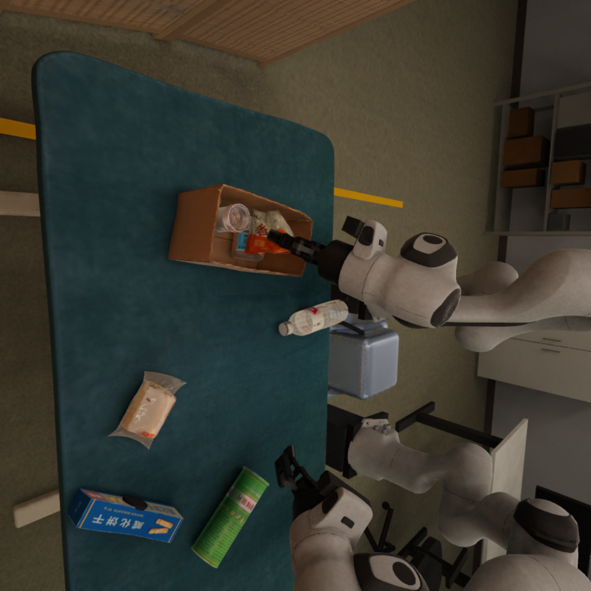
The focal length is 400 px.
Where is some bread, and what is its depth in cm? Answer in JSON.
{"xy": [163, 389], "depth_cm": 73.9}
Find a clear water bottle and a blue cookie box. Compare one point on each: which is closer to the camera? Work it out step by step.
Clear water bottle: pixel (337, 314), depth ≈ 105.6 cm
Blue cookie box: pixel (115, 519), depth ≈ 69.7 cm
Comparison: 69.7 < 105.6
Closer to the camera: blue cookie box
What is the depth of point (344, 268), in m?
0.658
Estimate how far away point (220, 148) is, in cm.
82.5
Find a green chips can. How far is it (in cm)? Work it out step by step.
Location: (212, 553)
Edge pixels: (216, 509), (242, 526)
Size in pixels = √((242 - 216)² + (526 - 509)²) = 31 px
True size ≈ 6.8 cm
Depth = focal length · true size / size in pixels = 400 · 6.8 / 31 = 87.7 cm
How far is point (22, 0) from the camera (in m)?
1.094
